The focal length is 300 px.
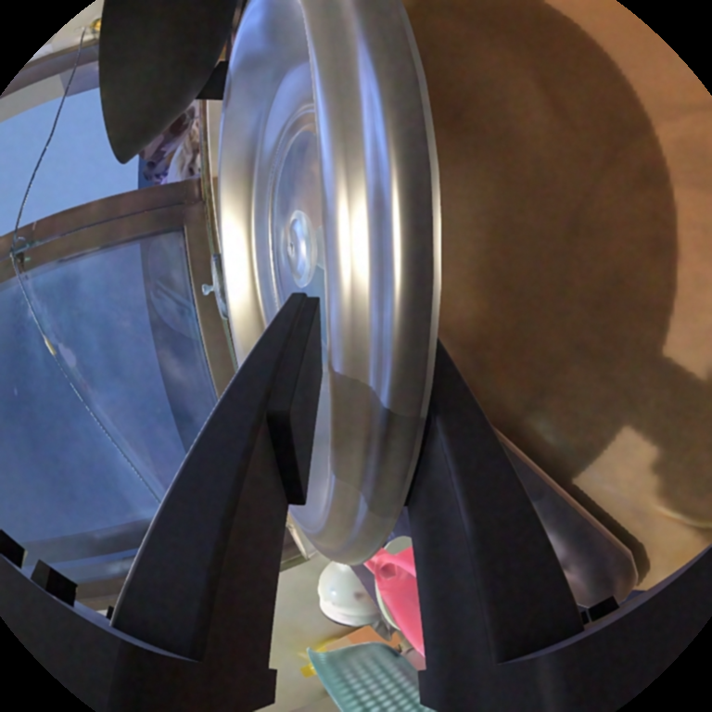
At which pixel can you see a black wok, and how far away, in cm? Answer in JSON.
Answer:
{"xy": [152, 98], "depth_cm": 15.0}

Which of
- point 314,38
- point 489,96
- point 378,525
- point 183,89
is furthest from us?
point 183,89

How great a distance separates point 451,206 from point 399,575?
313mm

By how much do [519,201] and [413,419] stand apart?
91mm

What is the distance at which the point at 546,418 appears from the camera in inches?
3.77

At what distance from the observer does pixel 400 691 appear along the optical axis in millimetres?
191

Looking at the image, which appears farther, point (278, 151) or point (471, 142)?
point (278, 151)

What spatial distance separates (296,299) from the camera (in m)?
0.07

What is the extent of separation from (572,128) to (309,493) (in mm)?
185

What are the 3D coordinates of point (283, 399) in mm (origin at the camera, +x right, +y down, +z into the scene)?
(-9, 6, 38)

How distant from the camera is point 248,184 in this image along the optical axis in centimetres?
24.5

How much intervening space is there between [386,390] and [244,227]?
299 mm

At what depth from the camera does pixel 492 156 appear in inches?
3.38

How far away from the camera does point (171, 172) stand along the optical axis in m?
0.63

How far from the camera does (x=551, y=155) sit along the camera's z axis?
0.07 m

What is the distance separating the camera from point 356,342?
0.128 feet

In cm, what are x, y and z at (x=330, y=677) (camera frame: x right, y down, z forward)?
(-3.0, 37.9, 21.3)

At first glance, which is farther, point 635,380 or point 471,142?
point 471,142
